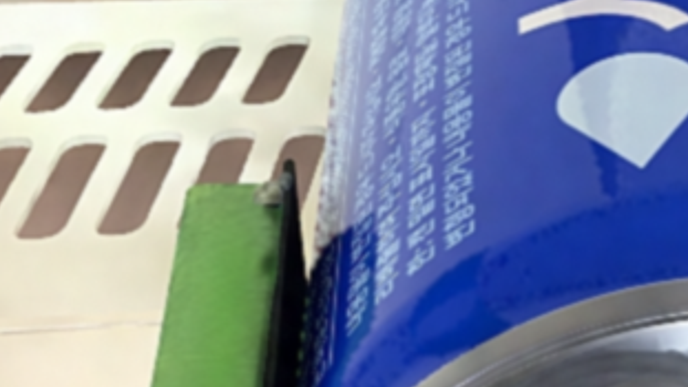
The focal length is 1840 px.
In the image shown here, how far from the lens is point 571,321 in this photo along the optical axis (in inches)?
3.67

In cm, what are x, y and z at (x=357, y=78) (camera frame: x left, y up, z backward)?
(-0.1, 0.9, -13.8)

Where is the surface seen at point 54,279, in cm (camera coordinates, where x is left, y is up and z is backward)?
(4.0, -1.2, -26.0)

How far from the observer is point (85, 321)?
252 millimetres

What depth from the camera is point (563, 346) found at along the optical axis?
0.093 metres

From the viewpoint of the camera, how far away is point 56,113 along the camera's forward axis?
0.952 ft

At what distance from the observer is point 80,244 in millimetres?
266

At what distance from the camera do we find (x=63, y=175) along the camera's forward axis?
14.12 inches

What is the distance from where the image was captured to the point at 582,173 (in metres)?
0.103

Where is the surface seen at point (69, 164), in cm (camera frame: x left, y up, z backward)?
(5.2, 0.6, -35.7)

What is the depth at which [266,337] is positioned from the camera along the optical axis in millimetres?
113

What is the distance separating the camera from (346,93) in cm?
14.0
